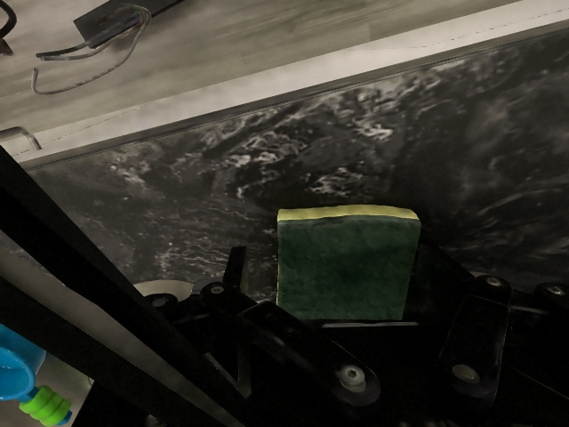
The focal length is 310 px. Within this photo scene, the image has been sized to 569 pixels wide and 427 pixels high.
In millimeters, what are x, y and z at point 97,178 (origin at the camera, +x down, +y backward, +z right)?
(-19, -172, -102)

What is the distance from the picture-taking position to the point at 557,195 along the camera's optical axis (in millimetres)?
179

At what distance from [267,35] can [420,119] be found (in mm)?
879

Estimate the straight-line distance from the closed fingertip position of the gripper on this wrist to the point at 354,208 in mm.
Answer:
28

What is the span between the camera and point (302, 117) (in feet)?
0.520

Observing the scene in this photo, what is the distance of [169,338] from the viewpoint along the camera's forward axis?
4.6cm

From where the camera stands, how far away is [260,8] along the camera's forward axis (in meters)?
0.869

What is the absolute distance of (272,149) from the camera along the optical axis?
16.6 centimetres

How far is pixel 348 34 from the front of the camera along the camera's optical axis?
2.951 feet

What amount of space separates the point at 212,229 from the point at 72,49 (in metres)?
0.656

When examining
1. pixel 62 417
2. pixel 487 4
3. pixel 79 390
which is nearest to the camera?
pixel 62 417

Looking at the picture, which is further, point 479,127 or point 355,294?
point 355,294

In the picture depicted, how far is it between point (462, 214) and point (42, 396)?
0.558 m

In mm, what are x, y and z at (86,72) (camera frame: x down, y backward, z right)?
(-420, -938, -590)

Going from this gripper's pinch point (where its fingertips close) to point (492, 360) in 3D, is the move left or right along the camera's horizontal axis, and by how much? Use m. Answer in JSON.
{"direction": "right", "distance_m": 0.024}

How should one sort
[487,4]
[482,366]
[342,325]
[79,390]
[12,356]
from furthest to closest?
1. [487,4]
2. [79,390]
3. [12,356]
4. [342,325]
5. [482,366]

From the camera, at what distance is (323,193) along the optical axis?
6.99 inches

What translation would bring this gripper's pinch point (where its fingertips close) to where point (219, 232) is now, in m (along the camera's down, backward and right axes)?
(-0.009, -0.017, -0.063)

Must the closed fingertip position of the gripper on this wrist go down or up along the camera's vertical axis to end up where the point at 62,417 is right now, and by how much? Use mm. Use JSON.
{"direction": "down", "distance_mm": 267}

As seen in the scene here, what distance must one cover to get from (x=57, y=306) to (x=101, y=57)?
44.37 inches

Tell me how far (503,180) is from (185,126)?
17.5 centimetres

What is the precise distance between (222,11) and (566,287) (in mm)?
998

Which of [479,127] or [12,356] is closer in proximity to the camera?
[479,127]

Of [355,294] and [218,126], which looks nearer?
[218,126]

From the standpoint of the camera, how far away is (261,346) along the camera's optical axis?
0.084m

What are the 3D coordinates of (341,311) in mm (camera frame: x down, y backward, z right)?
(61, -195, 35)

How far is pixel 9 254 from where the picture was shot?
0.030m
